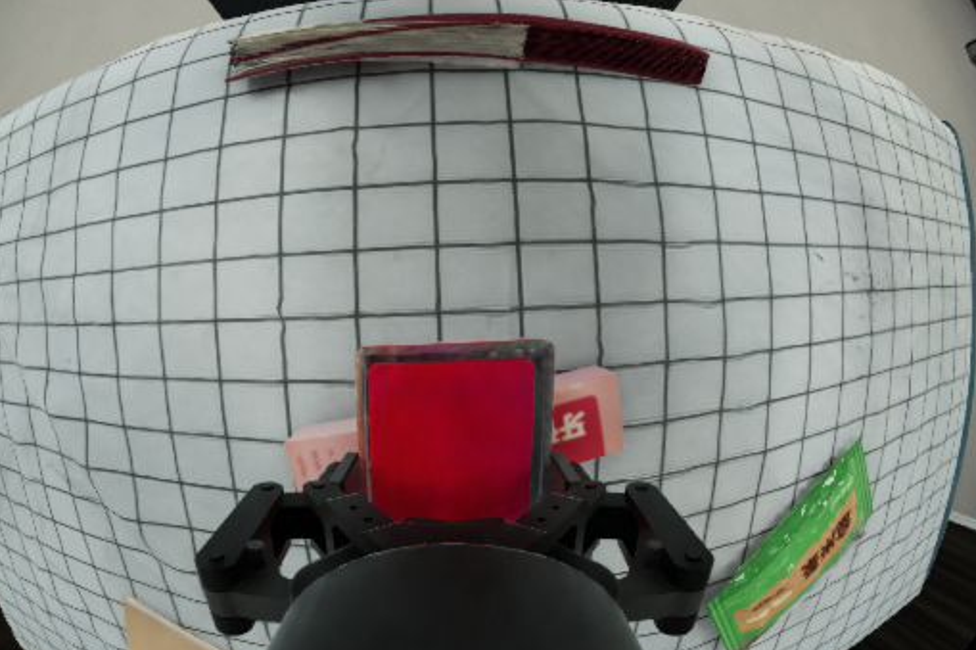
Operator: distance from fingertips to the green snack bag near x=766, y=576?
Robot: 27.8 cm.
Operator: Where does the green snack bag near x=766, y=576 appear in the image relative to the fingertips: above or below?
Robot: Below.
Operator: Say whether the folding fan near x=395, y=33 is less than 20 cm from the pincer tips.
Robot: No.
